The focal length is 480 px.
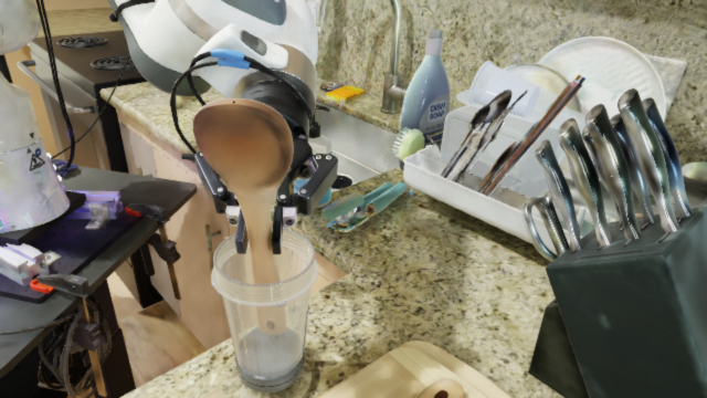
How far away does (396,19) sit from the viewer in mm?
1220

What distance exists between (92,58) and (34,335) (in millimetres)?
1233

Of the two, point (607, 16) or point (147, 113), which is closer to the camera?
point (607, 16)

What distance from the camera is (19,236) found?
0.83m

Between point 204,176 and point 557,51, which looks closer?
point 204,176

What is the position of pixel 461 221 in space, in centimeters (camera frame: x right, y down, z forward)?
(19.0, 4.0, 84.6)

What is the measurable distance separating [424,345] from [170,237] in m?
1.09

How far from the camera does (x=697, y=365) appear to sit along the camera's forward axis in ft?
1.30

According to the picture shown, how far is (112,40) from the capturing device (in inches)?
75.01

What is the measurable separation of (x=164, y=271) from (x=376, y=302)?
1.18 m

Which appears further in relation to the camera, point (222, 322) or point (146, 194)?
point (222, 322)

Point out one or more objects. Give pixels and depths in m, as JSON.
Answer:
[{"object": "wooden spoon", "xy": [221, 128], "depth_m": 0.326}, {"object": "orange sponge", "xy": [344, 97], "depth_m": 1.384}, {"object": "knife", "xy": [557, 182], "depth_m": 0.487}, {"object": "kitchen scissors", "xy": [557, 230], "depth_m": 0.539}]

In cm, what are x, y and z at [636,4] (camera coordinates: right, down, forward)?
(52.0, -35.6, 87.8)

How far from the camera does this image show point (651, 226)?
18.60 inches

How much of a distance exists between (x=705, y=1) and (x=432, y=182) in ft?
1.81

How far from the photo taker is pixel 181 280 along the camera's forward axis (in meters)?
1.50

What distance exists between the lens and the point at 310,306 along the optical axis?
63.8cm

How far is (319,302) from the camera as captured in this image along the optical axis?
0.65 m
